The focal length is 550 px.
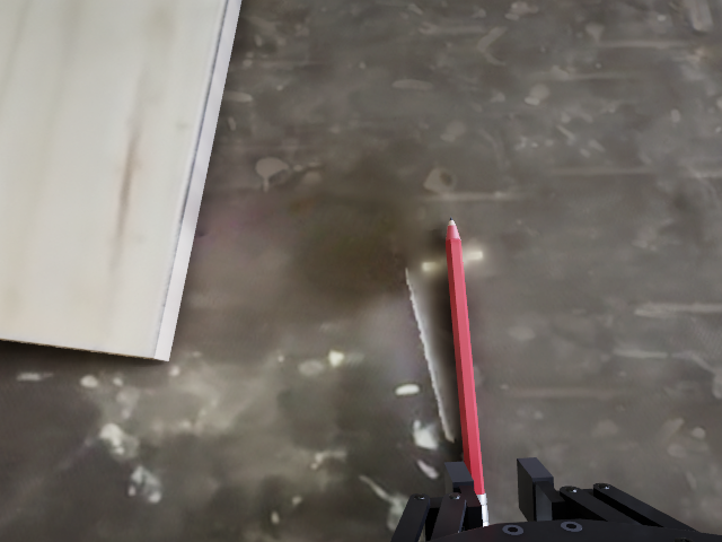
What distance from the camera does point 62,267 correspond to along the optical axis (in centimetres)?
22.5

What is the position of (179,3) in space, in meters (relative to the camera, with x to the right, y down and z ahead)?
(-0.083, -0.122, 0.253)

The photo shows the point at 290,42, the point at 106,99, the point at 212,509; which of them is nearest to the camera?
the point at 212,509

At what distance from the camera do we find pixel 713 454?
22.5 centimetres

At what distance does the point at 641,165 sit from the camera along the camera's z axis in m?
0.254

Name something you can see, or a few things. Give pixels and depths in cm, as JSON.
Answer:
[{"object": "red pencil", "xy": [455, 259], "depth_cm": 23.7}]

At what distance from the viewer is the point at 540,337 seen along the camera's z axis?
23.6 centimetres

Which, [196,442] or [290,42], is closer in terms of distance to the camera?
[196,442]

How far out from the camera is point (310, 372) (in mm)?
233

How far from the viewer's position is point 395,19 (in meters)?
0.271

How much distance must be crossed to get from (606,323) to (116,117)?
229 millimetres

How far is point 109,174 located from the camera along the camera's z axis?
235 mm

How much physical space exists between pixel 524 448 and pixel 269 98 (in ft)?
0.630

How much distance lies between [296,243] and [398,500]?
115 mm

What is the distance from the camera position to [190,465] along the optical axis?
0.224 m

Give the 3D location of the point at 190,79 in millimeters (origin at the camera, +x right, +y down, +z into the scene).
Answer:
(-75, -84, 245)

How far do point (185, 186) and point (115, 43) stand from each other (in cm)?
7.7

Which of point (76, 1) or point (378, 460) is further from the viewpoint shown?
point (76, 1)
